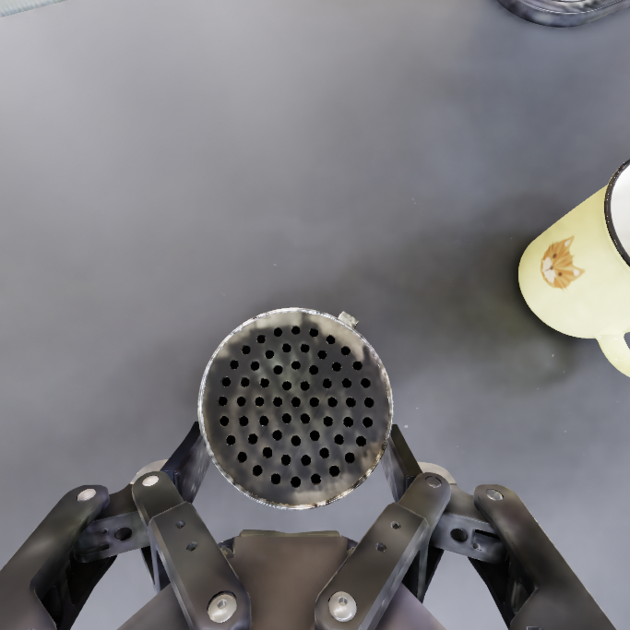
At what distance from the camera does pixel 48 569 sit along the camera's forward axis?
79 mm

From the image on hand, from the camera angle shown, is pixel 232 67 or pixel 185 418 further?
pixel 232 67

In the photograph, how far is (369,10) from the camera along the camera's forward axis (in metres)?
0.329

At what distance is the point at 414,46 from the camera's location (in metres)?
0.318

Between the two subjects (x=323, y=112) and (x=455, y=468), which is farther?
(x=323, y=112)

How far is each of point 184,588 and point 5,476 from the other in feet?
0.732

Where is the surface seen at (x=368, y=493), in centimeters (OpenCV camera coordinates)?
(3.5, 11.7, 20.9)

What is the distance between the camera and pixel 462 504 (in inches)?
4.34

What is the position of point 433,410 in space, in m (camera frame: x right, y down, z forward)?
(0.082, 0.067, 0.225)

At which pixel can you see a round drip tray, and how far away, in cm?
[279,396], 15.1 cm

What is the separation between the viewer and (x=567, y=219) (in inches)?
8.29

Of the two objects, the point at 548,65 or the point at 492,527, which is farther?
the point at 548,65

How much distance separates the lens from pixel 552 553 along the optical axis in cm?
8.6

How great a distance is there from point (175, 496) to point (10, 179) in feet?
1.026

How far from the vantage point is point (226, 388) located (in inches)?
5.92

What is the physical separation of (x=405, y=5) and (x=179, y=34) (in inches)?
8.82

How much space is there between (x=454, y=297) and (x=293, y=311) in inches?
5.75

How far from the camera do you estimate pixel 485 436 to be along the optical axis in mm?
222
